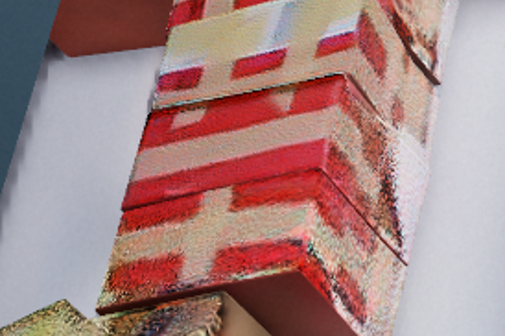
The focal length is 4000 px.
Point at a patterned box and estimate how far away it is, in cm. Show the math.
Pixel: (314, 41)
Opposite edges: (169, 29), (429, 81)
Size in the image = sqrt((429 - 169)^2 + (81 - 29)^2) = 265 px
Physical size: about 14.4 cm
Depth = focal length * physical size / size in the image = 4000 * 14.4 / 265 = 217.4 cm
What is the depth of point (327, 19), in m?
2.11
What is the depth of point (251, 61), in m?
2.13
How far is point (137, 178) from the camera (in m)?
2.11
